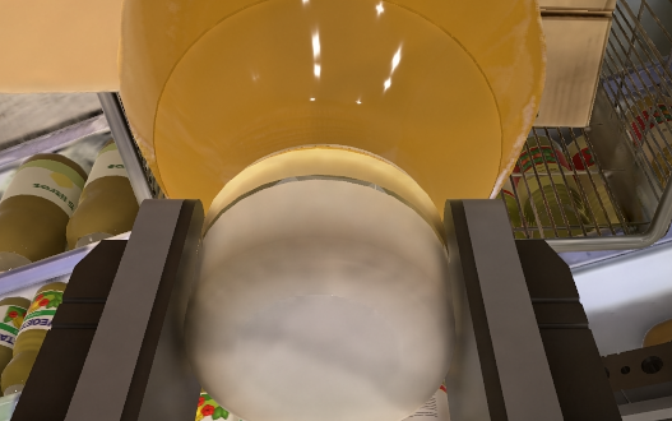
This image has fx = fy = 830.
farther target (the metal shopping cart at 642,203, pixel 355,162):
the metal shopping cart at 642,203
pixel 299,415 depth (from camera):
0.098 m
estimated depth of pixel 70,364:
0.086 m
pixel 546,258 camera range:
0.098 m
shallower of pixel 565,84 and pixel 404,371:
pixel 404,371
